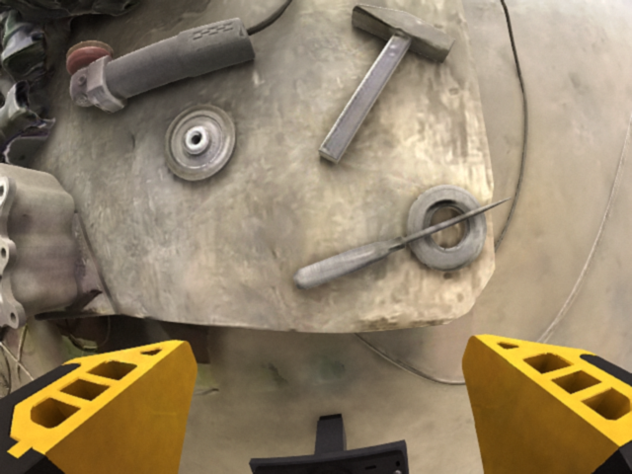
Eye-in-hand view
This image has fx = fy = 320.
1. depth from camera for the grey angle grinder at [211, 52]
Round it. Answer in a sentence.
Relative to the camera, the grey angle grinder at [211, 52] sits at a depth of 0.32 m.
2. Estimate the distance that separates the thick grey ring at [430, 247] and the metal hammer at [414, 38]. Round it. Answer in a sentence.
A straight line from the thick grey ring at [430, 247] to the metal hammer at [414, 38] would be 0.25 m long.
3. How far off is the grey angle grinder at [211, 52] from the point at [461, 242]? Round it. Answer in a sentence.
The distance separating the point at [461, 242] and the grey angle grinder at [211, 52] is roughly 0.37 m.
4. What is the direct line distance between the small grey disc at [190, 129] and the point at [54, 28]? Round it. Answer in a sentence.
The point at [54, 28] lies at a distance from the small grey disc at [190, 129] of about 0.38 m.
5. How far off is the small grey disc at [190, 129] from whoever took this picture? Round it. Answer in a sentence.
The depth of the small grey disc at [190, 129] is 0.35 m.
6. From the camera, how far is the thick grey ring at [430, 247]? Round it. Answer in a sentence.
The distance from the camera to the thick grey ring at [430, 247] is 0.34 m.
